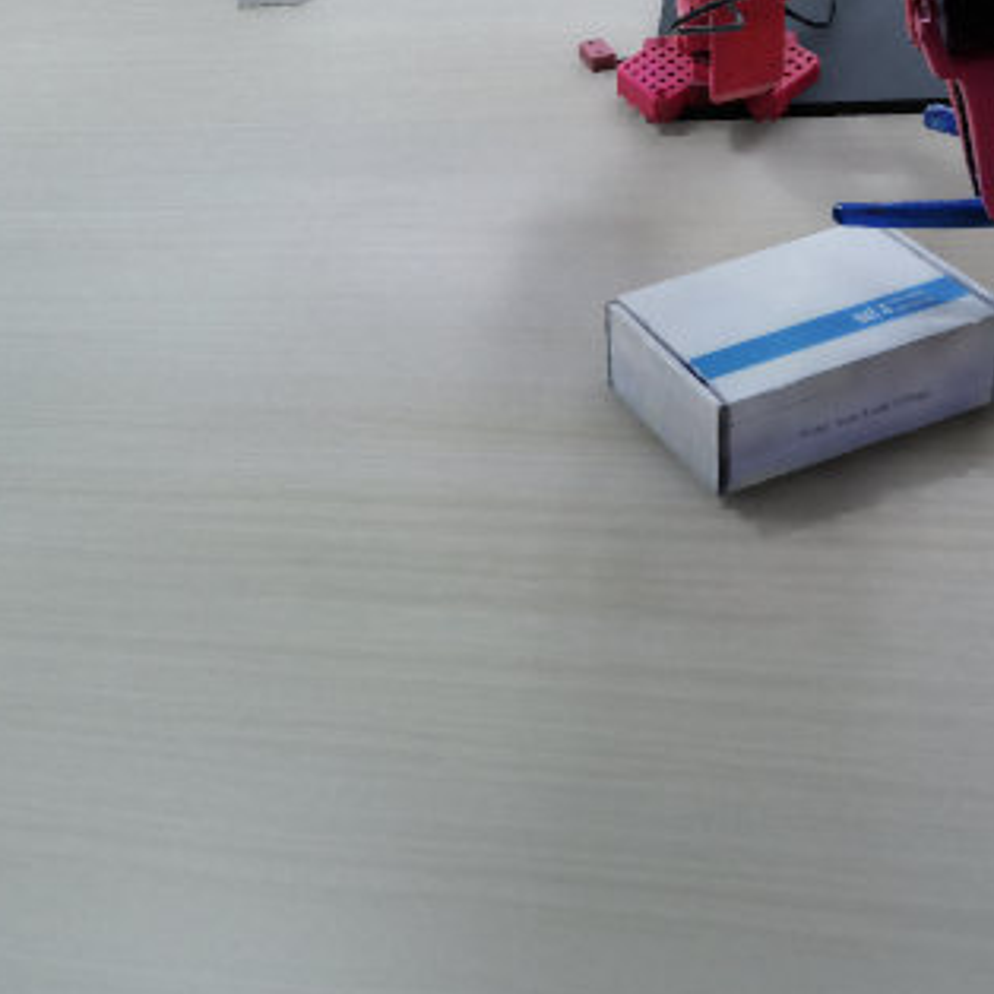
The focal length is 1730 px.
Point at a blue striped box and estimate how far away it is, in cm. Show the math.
Location: (736, 346)
Opposite edges: (633, 408), (985, 291)
Apparent size = √((985 − 633)² + (408 − 291)²) = 371 px
Actual size ≈ 14.8 cm
Depth = focal length × actual size ÷ apparent size = 1730 × 14.8 ÷ 371 = 69.0 cm
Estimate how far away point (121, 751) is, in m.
0.62
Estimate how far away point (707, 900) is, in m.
0.53
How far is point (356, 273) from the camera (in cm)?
87.7
